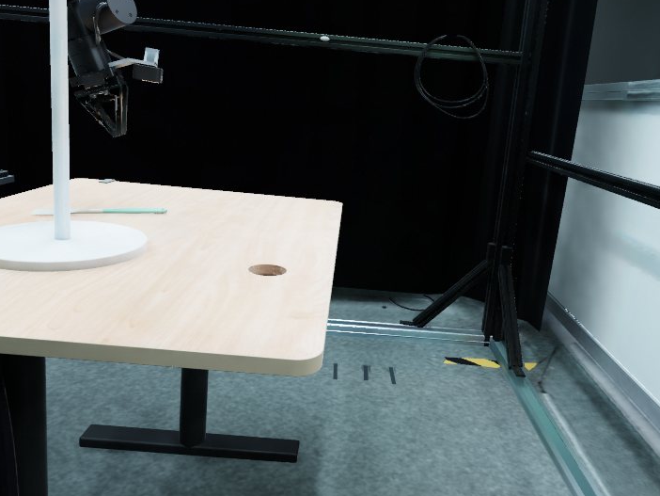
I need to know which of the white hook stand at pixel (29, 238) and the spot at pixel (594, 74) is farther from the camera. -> the spot at pixel (594, 74)
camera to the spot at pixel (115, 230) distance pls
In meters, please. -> roughly 0.83 m
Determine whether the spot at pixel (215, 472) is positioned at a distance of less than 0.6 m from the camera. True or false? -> false
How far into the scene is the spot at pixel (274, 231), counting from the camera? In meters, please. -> roughly 0.94 m
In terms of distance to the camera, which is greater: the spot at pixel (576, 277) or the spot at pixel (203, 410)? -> the spot at pixel (576, 277)
